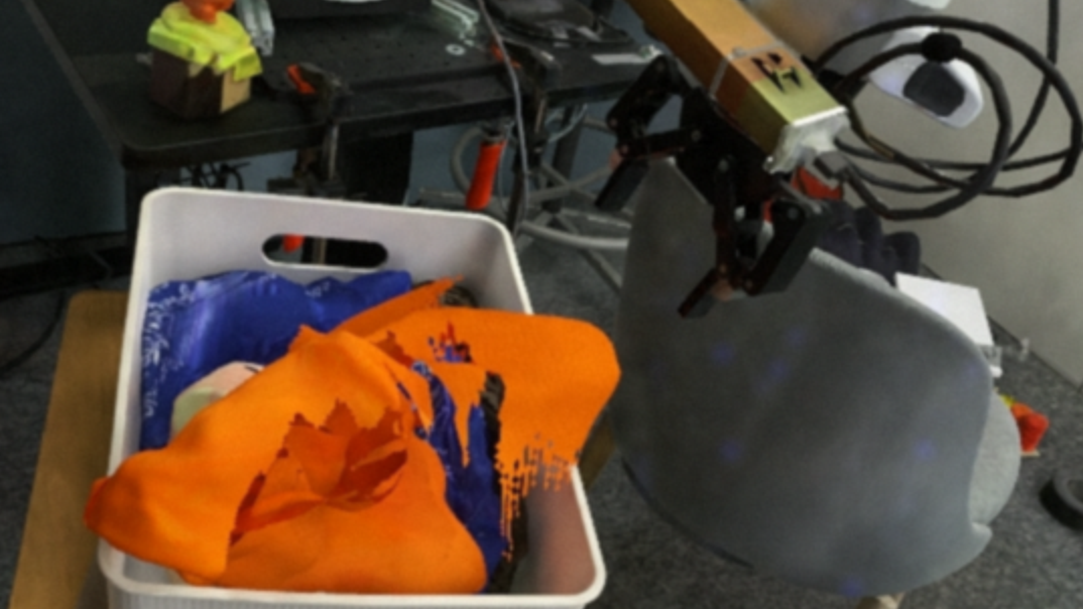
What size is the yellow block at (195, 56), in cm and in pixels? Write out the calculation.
Real size ≈ 10.0 cm
Endpoints: (173, 4), (219, 112)
Size in the image = √((219 - 173)² + (112 - 4)²) = 117 px
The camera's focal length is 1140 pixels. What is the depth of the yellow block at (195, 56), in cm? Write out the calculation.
Distance from the camera = focal length · real size / size in the image = 1140 · 10.0 / 117 = 97.4 cm
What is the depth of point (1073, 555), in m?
1.992
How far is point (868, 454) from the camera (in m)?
1.111
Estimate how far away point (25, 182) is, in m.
2.140
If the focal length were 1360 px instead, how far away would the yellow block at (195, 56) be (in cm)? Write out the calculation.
Distance from the camera = focal length · real size / size in the image = 1360 · 10.0 / 117 = 116.2 cm
